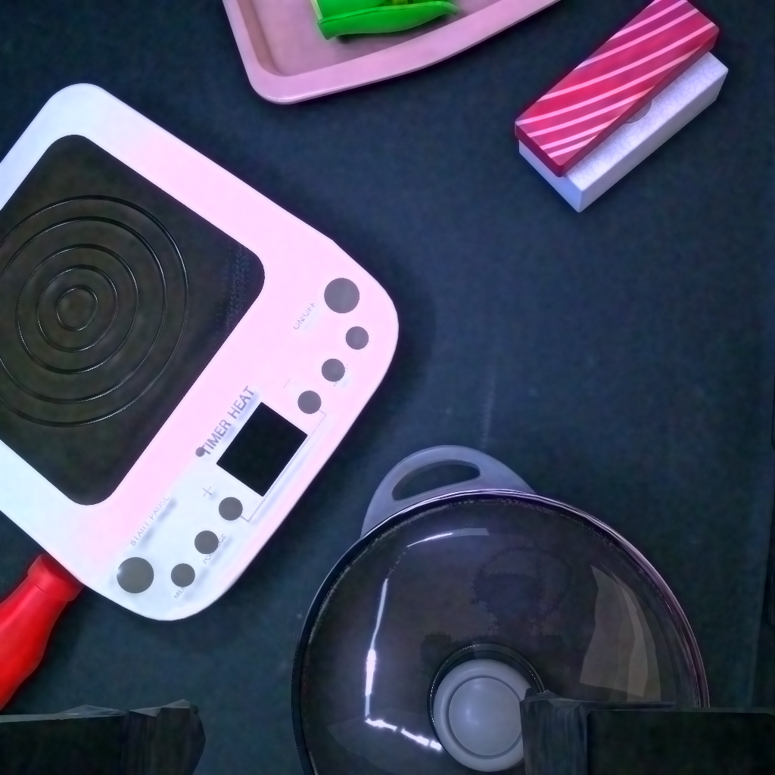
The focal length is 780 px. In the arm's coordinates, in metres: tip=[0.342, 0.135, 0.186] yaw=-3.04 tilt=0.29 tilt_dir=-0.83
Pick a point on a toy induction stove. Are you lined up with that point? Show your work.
Toy induction stove: pixel (110, 376)
Spot straight below the gripper: (428, 644)
Gap right in the image ~ -0.125 m
Gap up in the image ~ 0.088 m
Image right, in the arm's axes = (cos(yaw), sin(yaw)) = (cos(-3.04), sin(-3.04)) = (-0.995, -0.101)
Image up, in the arm's axes = (-sin(yaw), cos(yaw)) = (0.101, -0.995)
Move = gap right * image right + gap up * image up = -0.125 * (-0.995, -0.101) + 0.088 * (0.101, -0.995) = (0.133, -0.075) m
New position = tip + move = (0.342, 0.135) + (0.133, -0.075) = (0.475, 0.060) m
Length of the move = sqrt(0.133**2 + (-0.075)**2) = 0.153 m
Lined up (within 0.02 m)? 0.153 >= 0.02, so no
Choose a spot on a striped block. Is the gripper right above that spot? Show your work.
Striped block: pixel (602, 78)
Spot straight below the gripper: (428, 644)
Gap right in the image ~ 0.060 m
Gap up in the image ~ 0.193 m
Image right, in the arm's axes = (cos(yaw), sin(yaw)) = (cos(-3.04), sin(-3.04)) = (-0.995, -0.101)
Image up, in the arm's axes = (-sin(yaw), cos(yaw)) = (0.101, -0.995)
Move = gap right * image right + gap up * image up = 0.060 * (-0.995, -0.101) + 0.193 * (0.101, -0.995) = (-0.040, -0.198) m
New position = tip + move = (0.342, 0.135) + (-0.040, -0.198) = (0.302, -0.063) m
Length of the move = sqrt((-0.040)**2 + (-0.198)**2) = 0.202 m
Lined up (within 0.02 m)? 0.202 >= 0.02, so no
